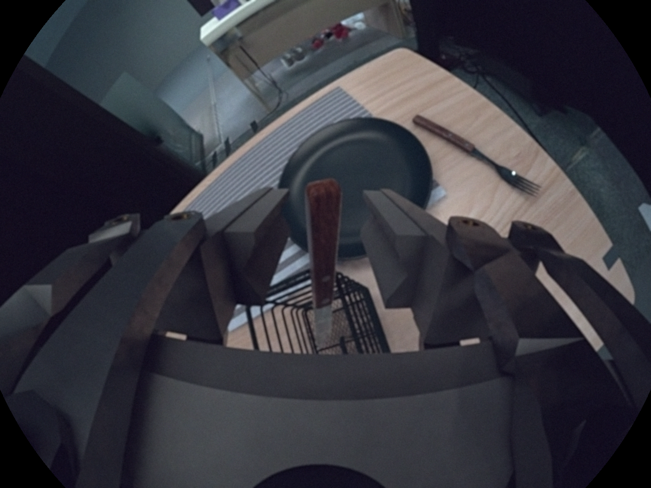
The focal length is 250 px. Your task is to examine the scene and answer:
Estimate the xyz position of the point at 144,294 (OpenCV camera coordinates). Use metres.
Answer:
(-0.019, 0.005, 0.020)

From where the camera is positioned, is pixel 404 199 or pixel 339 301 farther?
pixel 339 301

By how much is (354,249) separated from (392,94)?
276 mm

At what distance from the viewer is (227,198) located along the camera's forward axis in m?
0.424

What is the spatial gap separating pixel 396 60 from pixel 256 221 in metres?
0.491

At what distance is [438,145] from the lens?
29.2cm

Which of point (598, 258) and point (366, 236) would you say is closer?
point (366, 236)

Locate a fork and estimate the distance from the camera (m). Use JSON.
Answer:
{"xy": [437, 129], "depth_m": 0.286}

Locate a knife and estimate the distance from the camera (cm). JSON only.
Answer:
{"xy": [323, 217], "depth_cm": 10.9}

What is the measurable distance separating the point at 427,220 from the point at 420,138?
0.989ft

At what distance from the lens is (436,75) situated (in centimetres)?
32.5

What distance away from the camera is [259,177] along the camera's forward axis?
403 millimetres

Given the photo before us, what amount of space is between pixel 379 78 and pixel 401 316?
1.311 ft

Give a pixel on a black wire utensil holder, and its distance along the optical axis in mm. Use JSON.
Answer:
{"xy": [339, 282], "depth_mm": 161}

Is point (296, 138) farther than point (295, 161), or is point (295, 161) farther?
point (296, 138)

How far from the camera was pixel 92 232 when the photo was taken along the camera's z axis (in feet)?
3.335

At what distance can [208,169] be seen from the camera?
1.659 m

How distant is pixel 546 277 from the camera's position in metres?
0.195

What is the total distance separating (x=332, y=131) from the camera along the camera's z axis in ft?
1.118

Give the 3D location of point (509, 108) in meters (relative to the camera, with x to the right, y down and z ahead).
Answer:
(0.950, -0.701, 0.877)
